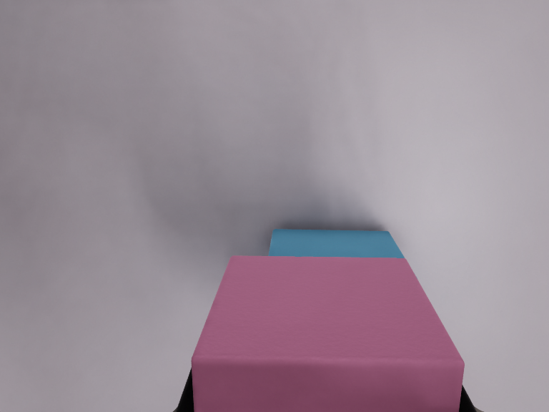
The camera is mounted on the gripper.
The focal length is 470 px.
Question: Between the spot at pixel (417, 290) and the spot at pixel (181, 274), what's the distance? In millimetres, please.
Answer: 148 mm

Question: Looking at this photo, what's the depth of the spot at pixel (305, 171)? In millimetres, please.
Answer: 232 mm

Question: For this image, determine the depth of the spot at pixel (181, 274). In millimetres, please.
Answer: 249 mm

Question: depth of the spot at pixel (417, 290)
In millimetres, please.
Answer: 133 mm

Question: Compare the depth of the spot at pixel (444, 48) and the spot at pixel (23, 377). Which is farther?
Answer: the spot at pixel (23, 377)

Question: Find the distance between the spot at pixel (546, 366) and the camera. In millimetres, please.
Answer: 253 mm

